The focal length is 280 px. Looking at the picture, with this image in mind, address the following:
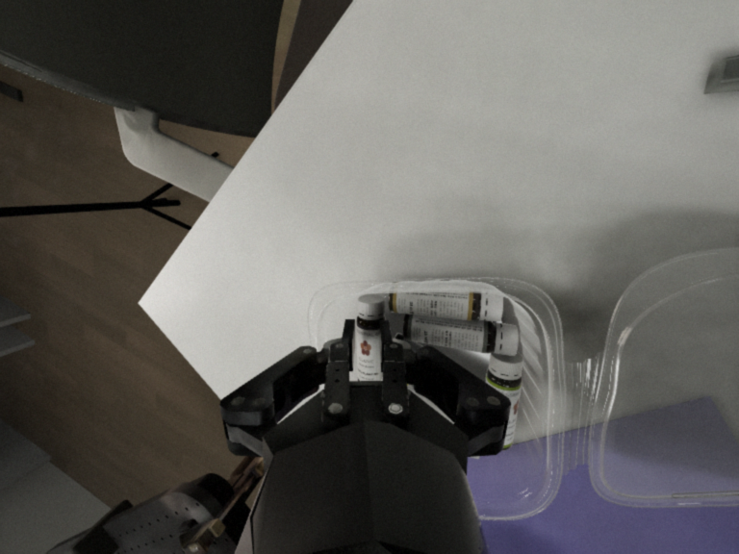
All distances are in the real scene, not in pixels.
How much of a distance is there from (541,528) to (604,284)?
231 mm

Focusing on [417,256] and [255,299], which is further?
[255,299]

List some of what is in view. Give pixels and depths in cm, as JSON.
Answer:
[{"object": "bottle", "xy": [437, 332], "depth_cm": 20.3}]

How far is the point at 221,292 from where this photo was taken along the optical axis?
11.43 inches

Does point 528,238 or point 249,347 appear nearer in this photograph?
point 528,238

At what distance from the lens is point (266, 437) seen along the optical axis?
0.12 m

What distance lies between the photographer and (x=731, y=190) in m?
0.15

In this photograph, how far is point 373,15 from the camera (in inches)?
7.12

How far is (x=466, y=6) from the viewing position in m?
0.17

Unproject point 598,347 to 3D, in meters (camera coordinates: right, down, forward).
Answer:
(0.160, 0.049, 0.197)

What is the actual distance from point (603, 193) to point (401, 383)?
0.546 ft

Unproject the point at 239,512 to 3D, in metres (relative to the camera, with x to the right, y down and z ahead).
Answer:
(-0.178, 0.321, 0.386)

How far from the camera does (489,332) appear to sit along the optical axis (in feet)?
0.64

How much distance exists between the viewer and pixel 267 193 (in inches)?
9.50

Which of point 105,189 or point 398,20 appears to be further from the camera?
point 105,189

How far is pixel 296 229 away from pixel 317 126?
0.268ft

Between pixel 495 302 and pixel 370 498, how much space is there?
0.497 feet

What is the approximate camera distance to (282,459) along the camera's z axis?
3.46 inches
